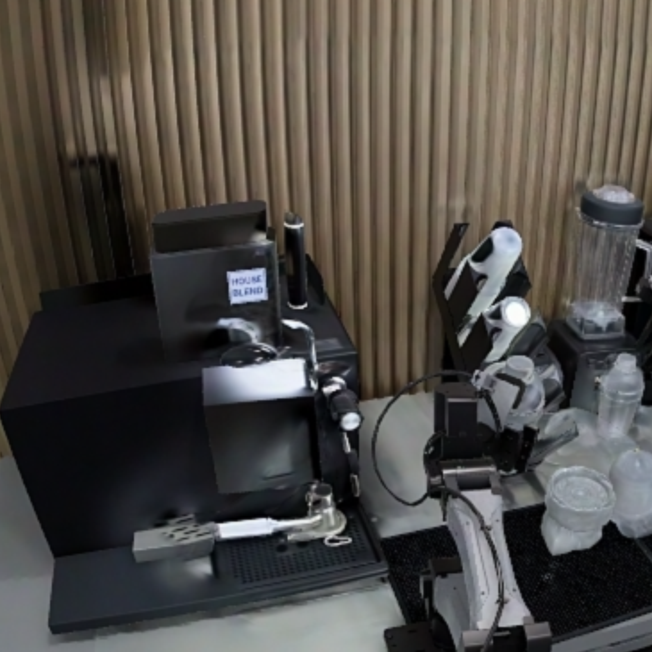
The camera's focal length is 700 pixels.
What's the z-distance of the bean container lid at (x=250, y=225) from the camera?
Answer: about 995mm
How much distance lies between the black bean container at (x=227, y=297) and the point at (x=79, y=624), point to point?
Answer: about 558mm
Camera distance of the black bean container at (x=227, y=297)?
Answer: about 1029mm
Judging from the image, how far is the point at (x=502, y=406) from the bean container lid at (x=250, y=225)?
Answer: about 435mm
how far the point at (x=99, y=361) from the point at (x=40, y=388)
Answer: about 108mm
